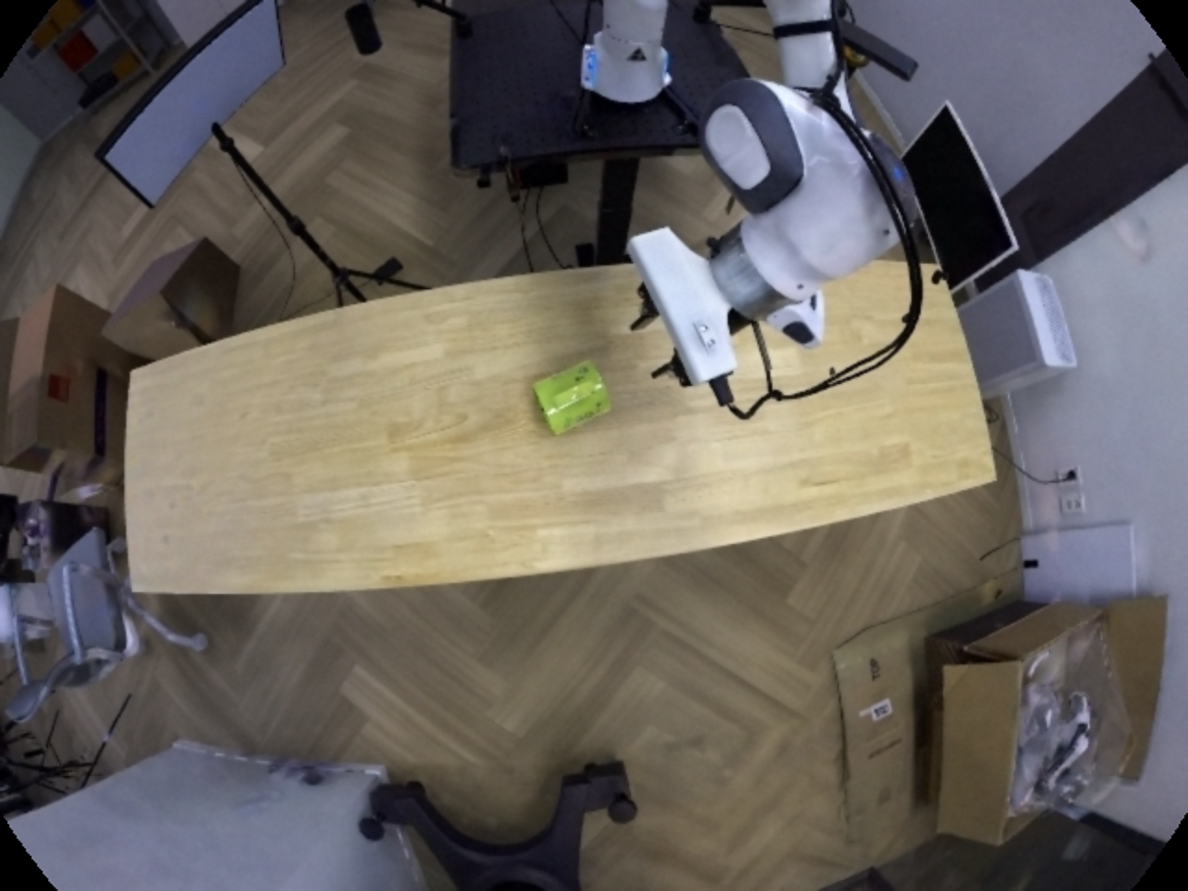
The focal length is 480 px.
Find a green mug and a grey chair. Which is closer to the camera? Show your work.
Green mug: at (559, 398), depth ~ 65.9 cm
Grey chair: at (103, 628), depth ~ 85.6 cm
Depths: 65.9 < 85.6
Closer: green mug
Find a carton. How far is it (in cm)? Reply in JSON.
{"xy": [166, 325], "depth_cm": 111.5}
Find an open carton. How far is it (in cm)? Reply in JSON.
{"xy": [1010, 721], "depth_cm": 88.9}
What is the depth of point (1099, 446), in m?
1.057
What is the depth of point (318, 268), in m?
1.545
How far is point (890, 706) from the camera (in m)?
1.340
